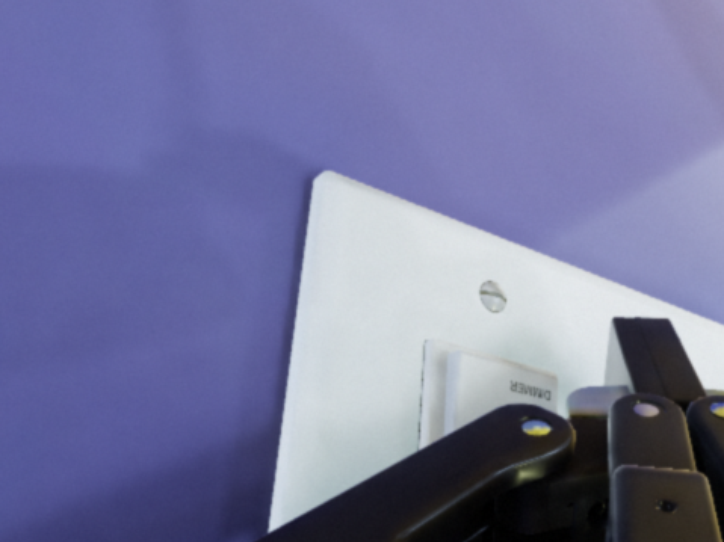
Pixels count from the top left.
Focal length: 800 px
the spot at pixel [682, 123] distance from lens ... 23.9 cm
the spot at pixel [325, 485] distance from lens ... 13.4 cm
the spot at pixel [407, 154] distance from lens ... 17.6 cm
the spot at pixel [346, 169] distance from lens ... 16.6 cm
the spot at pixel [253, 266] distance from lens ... 14.8 cm
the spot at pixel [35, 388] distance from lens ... 12.4 cm
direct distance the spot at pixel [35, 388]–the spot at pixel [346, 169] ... 7.1 cm
